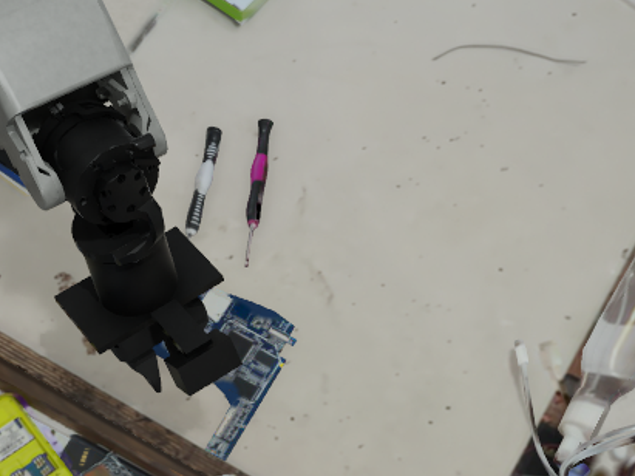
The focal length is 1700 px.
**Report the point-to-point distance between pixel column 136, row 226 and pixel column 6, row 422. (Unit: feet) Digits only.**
0.8

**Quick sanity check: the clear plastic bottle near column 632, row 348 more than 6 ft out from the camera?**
No

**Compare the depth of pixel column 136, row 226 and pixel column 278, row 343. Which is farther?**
pixel column 278, row 343

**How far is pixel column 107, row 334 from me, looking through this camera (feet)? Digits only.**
3.8

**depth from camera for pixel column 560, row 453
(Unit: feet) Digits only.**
4.2

